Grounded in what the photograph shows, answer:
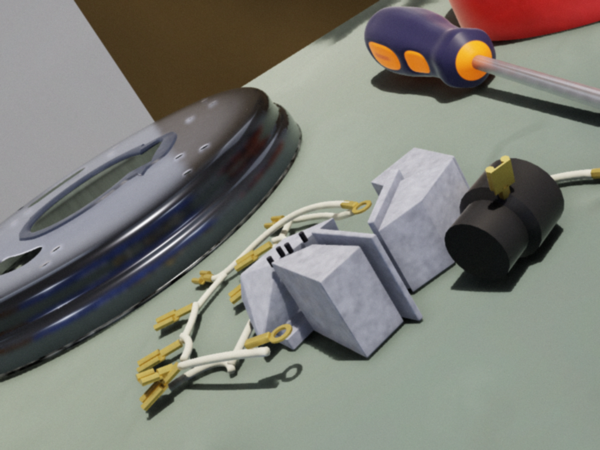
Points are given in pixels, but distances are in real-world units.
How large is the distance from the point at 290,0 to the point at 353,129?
133.2cm

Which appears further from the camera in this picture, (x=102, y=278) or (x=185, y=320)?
(x=102, y=278)

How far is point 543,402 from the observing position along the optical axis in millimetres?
144

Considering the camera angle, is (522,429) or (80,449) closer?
(522,429)

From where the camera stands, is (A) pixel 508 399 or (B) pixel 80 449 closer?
(A) pixel 508 399

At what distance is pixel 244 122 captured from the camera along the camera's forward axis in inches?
13.84

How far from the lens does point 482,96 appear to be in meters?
0.302

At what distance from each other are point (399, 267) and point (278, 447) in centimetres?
5.8

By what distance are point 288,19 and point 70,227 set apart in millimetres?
1353

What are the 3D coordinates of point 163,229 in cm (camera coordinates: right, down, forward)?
(-5.8, 0.2, 30.6)

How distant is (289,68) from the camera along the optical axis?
568 mm

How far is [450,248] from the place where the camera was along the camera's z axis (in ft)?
0.607

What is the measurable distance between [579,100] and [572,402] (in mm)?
124

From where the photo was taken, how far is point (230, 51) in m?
1.610

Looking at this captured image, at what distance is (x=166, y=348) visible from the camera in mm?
241

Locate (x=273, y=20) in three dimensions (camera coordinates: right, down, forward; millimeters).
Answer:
(-59, -460, 1616)

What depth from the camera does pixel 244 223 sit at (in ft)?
1.056
